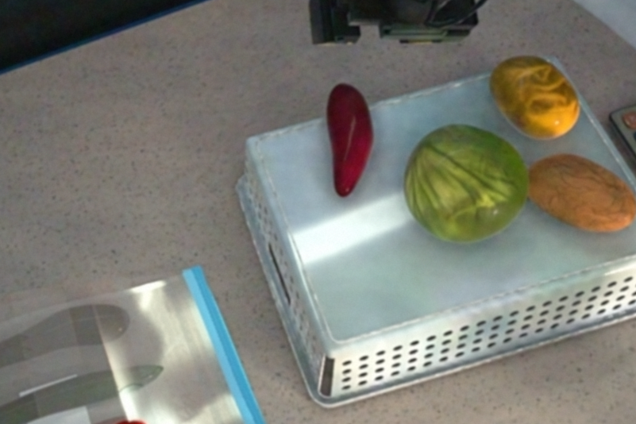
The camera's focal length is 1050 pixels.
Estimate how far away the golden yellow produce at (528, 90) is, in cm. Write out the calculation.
True span ≈ 8.4 cm
Edges: (500, 62), (568, 130)
Apparent span = √((568 − 500)² + (130 − 62)²) = 96 px
Depth = focal length × true span ÷ apparent span = 1050 × 8.4 ÷ 96 = 91.9 cm
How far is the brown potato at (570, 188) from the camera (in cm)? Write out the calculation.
True span ≈ 9.1 cm
Edges: (528, 167), (633, 219)
Apparent span = √((633 − 528)² + (219 − 167)²) = 117 px
Depth = focal length × true span ÷ apparent span = 1050 × 9.1 ÷ 117 = 81.7 cm
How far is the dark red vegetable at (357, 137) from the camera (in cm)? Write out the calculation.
True span ≈ 3.9 cm
Edges: (329, 141), (373, 136)
Apparent span = √((373 − 329)² + (141 − 136)²) = 44 px
Depth = focal length × true span ÷ apparent span = 1050 × 3.9 ÷ 44 = 93.1 cm
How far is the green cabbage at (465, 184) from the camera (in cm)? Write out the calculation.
True span ≈ 9.8 cm
Edges: (405, 165), (523, 204)
Apparent span = √((523 − 405)² + (204 − 165)²) = 124 px
Depth = focal length × true span ÷ apparent span = 1050 × 9.8 ÷ 124 = 83.0 cm
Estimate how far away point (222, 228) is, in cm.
101.4
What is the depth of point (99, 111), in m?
1.116
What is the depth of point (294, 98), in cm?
110.3
